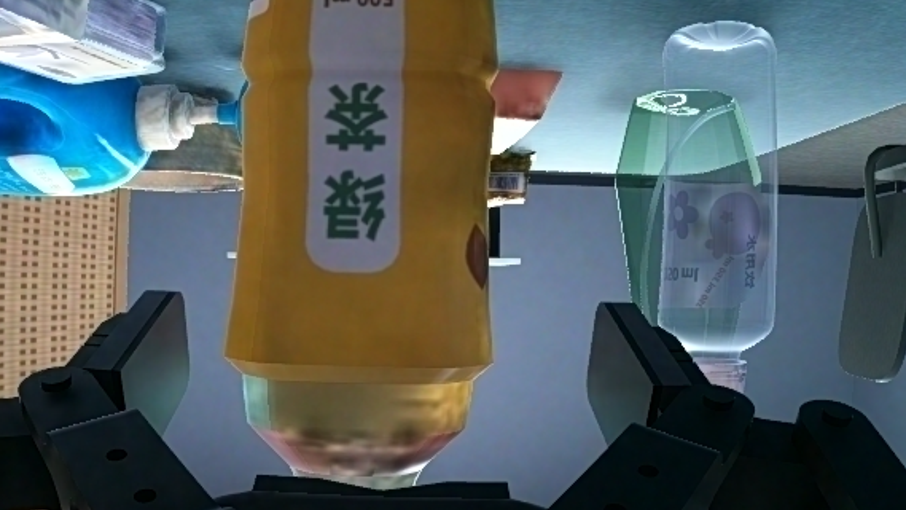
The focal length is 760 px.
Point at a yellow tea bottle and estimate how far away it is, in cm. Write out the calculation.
Pixel: (397, 50)
Opposite edges: (242, 141), (491, 145)
Apparent size = sqrt((491 - 242)^2 + (145 - 141)^2) = 249 px
True size ≈ 5.5 cm
Distance from the camera = focal length * true size / apparent size = 760 * 5.5 / 249 = 16.8 cm
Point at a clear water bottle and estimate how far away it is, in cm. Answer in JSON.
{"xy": [725, 182], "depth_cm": 30.2}
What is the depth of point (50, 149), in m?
0.381
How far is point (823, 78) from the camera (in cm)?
38.0
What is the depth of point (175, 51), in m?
0.395
